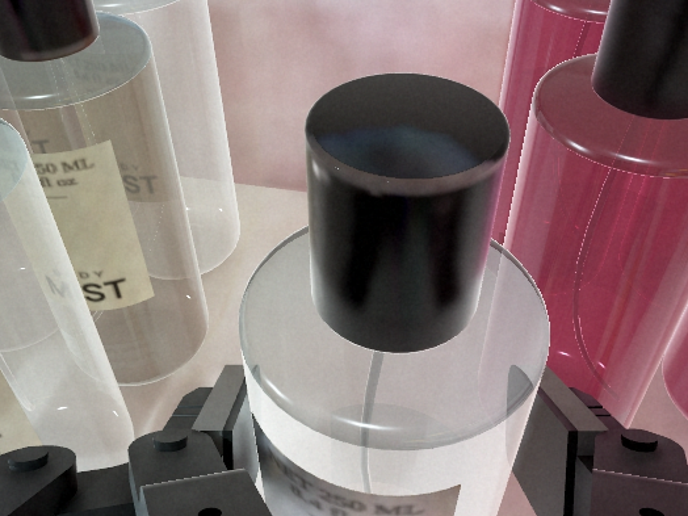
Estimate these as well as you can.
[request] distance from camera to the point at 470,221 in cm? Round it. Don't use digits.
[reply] nine centimetres
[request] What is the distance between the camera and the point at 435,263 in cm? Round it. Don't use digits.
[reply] ten centimetres
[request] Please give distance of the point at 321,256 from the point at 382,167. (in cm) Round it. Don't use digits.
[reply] two centimetres
